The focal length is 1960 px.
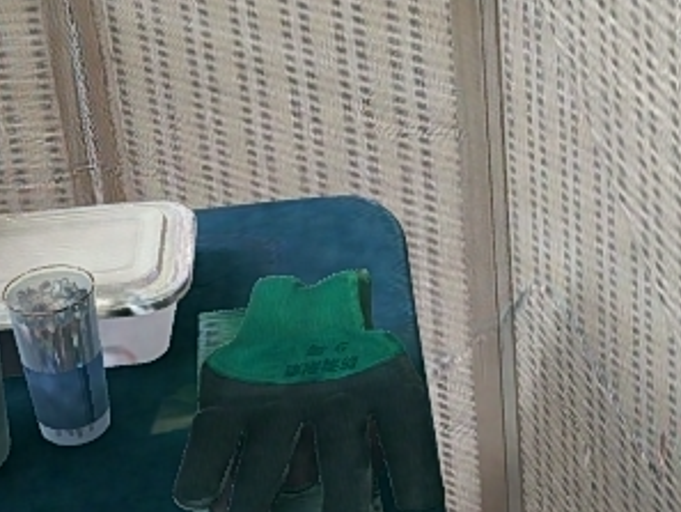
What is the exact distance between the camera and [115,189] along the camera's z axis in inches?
76.78

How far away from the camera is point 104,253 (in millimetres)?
1237

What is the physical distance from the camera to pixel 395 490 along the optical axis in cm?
98.2

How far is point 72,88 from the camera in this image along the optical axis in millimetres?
1914

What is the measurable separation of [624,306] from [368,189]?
395mm

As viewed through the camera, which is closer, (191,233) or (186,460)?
(186,460)

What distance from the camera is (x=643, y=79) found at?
4.153 ft

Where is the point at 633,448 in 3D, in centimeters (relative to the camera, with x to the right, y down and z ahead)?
(21.8, 14.4, 145.0)

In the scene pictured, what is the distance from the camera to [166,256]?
123.3 centimetres

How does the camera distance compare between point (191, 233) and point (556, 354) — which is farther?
point (556, 354)

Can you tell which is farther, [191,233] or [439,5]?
[439,5]

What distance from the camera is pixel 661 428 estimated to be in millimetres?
1384

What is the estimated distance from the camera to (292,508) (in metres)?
0.987

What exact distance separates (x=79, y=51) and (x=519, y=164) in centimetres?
52.9

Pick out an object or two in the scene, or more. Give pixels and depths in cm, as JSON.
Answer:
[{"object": "clear cylindrical container", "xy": [47, 368], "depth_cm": 113.6}]

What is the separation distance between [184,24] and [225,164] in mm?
138

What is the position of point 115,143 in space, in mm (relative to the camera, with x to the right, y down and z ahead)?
(-218, -109, 1920)

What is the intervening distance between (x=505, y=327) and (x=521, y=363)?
0.114ft
